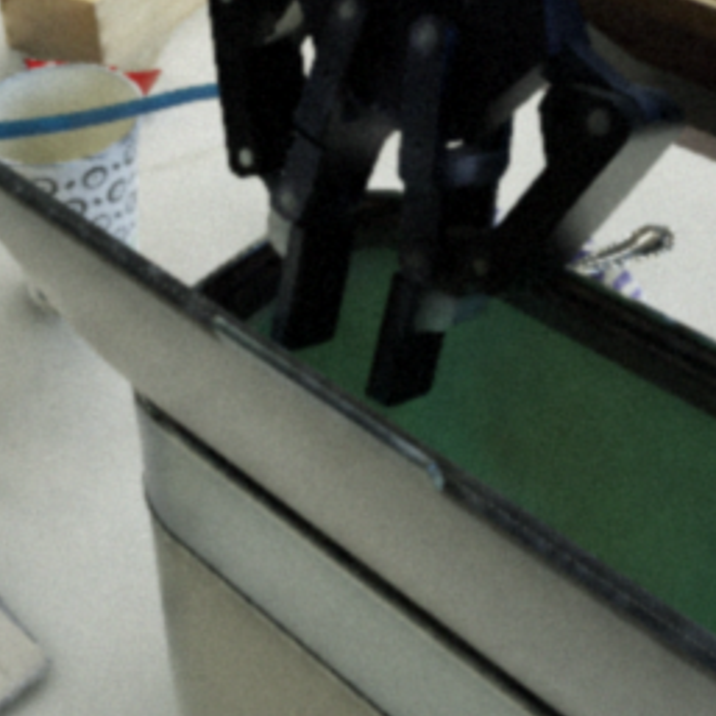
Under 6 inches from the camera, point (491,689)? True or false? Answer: False.
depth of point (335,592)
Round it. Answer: Roughly 13 inches.
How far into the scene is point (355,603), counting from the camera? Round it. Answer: Roughly 13 inches.
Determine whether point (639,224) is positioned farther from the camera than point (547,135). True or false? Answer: True.
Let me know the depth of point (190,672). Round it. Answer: Roughly 17 inches.
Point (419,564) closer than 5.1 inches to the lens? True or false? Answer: False.
